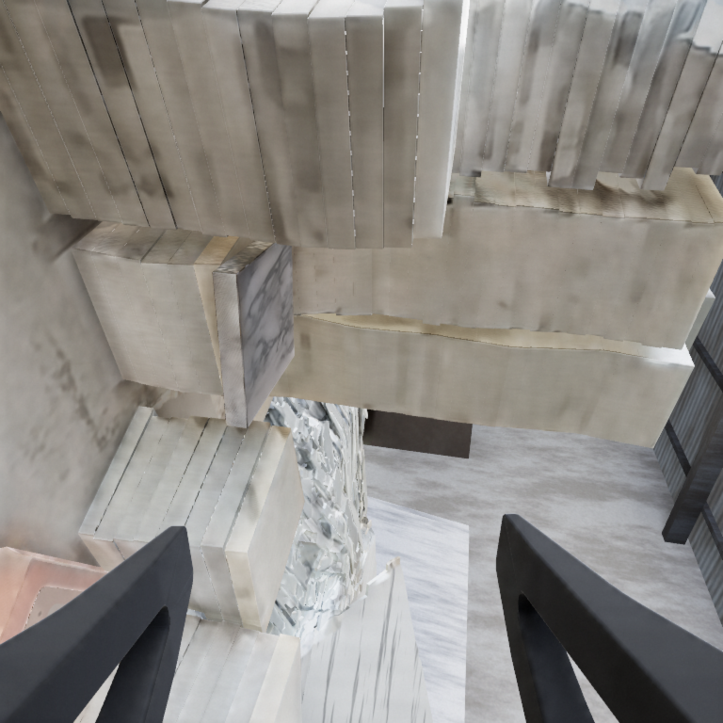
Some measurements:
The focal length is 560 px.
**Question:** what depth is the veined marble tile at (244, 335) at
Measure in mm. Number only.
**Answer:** 319

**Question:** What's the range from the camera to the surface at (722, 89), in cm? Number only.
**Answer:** 30.8

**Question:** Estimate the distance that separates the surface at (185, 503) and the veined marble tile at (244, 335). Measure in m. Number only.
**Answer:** 0.122

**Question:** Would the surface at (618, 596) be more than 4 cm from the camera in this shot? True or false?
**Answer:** True

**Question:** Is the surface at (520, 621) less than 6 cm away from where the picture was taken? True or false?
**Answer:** False

